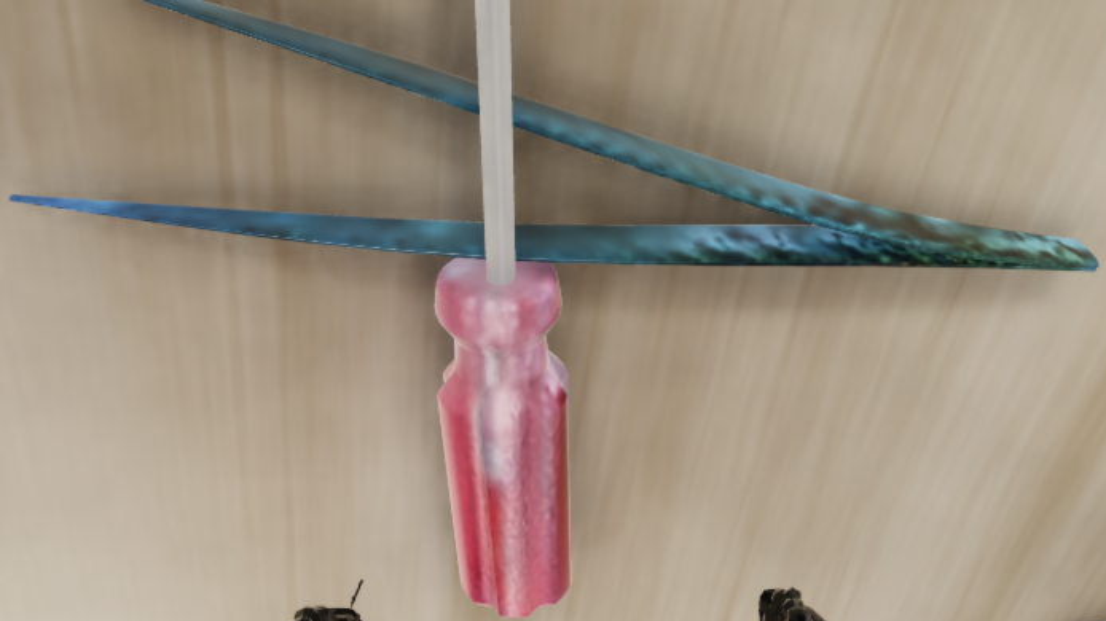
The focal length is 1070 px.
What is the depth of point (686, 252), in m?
0.12
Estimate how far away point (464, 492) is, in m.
0.13
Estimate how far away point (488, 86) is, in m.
0.10
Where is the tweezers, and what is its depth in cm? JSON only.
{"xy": [866, 242], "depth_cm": 12.7}
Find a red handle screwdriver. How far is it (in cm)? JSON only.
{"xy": [509, 480], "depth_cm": 12.5}
